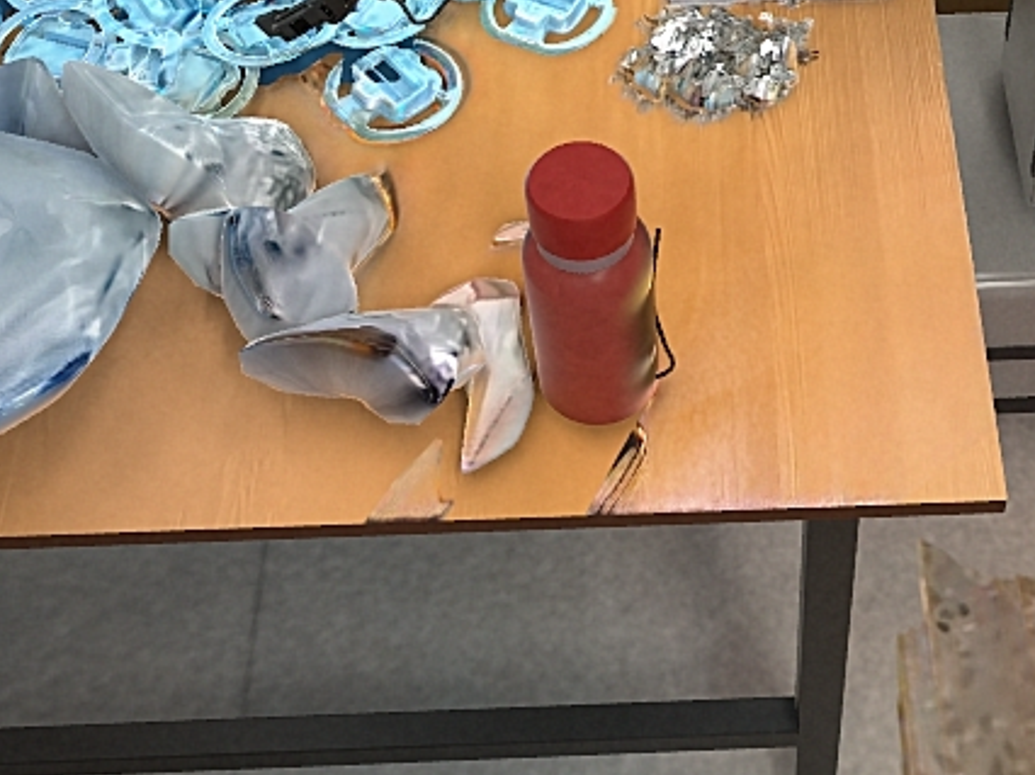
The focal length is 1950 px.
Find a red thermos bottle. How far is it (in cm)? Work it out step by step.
Pixel: (581, 358)
Endpoints: (532, 331), (657, 315)
Size in pixels = √((657 - 532)² + (331 - 315)²) = 126 px
True size ≈ 8.3 cm
Distance from the camera = focal length × true size / size in pixels = 1950 × 8.3 / 126 = 128.5 cm
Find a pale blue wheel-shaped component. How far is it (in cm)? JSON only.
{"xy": [555, 8], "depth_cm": 157.9}
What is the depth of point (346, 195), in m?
1.41
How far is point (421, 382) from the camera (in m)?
1.29
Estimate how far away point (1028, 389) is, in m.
2.11
